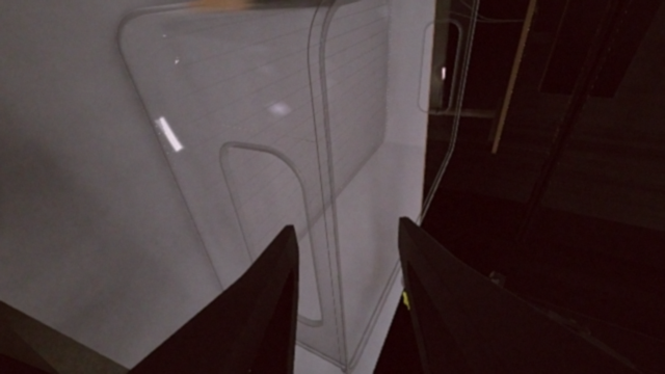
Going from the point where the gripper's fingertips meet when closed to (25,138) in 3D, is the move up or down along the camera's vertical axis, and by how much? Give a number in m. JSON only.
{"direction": "up", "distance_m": 0.030}

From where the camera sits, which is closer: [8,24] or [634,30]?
[8,24]

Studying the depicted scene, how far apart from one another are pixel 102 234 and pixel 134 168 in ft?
0.081

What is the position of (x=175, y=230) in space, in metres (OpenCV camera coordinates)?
(-0.067, 0.018, 0.131)

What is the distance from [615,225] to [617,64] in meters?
0.756

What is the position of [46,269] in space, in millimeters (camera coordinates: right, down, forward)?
(-87, 25, 94)

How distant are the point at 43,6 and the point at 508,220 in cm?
200.8

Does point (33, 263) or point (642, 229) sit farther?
point (642, 229)

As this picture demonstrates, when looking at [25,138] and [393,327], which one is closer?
[25,138]

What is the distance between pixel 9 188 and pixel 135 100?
0.042m

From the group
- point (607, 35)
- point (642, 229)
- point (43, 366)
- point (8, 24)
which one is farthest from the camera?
point (642, 229)

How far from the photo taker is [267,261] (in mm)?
81

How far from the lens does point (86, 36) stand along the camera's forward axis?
0.295ft

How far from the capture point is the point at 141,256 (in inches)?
4.74

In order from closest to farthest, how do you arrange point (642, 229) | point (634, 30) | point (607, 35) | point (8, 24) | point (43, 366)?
1. point (8, 24)
2. point (43, 366)
3. point (607, 35)
4. point (634, 30)
5. point (642, 229)

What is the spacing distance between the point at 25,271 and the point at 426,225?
1.729 meters

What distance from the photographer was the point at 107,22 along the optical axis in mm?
94

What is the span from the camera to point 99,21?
0.092 m

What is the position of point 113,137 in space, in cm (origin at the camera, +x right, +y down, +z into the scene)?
(-7.3, -1.6, 10.2)

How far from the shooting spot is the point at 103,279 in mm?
109

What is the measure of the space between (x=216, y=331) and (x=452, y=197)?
76.43 inches

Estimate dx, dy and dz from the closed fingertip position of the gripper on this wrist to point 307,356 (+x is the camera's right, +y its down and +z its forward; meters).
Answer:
(-0.030, 0.146, 0.184)

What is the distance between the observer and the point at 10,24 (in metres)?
0.076

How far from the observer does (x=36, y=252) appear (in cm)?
9.1

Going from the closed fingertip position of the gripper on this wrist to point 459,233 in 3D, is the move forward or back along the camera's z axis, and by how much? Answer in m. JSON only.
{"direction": "forward", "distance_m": 1.504}

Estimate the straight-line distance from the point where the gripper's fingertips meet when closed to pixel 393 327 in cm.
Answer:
170.2

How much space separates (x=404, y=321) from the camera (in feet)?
5.332
